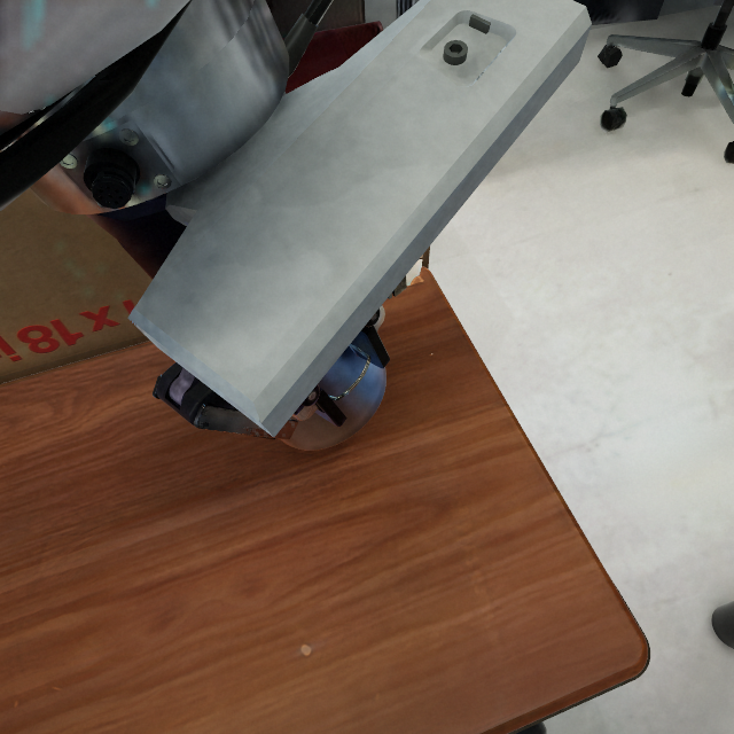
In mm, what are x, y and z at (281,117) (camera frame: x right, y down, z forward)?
(-22, -66, 146)

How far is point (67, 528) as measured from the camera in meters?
0.376

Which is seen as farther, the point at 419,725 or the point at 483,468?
the point at 483,468

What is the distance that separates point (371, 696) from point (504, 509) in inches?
5.52

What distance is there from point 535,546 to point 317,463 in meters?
0.156

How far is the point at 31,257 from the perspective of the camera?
0.375 metres

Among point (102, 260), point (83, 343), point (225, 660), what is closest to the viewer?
point (225, 660)

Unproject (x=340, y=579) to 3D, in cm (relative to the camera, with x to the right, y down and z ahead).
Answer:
(-1.7, 13.4, 35.0)

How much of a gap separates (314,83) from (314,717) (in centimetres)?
31.6

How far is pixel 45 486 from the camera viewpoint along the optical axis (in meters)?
0.393

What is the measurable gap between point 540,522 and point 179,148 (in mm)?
320

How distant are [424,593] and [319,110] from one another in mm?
295

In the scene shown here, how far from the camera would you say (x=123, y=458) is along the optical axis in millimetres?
404

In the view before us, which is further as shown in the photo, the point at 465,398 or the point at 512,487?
the point at 465,398

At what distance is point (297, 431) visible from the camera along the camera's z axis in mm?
338

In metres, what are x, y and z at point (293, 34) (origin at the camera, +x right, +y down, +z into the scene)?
(-0.025, -0.113, 0.189)

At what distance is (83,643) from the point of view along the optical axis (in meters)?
0.335

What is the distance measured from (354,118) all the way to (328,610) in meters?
0.296

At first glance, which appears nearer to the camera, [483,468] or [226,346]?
[226,346]

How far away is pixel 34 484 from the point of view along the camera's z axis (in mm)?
395

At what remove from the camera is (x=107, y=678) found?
0.324 metres

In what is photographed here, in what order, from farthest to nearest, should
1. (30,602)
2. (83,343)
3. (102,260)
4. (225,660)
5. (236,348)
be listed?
(83,343), (102,260), (30,602), (225,660), (236,348)

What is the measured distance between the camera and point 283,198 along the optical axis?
0.123 metres
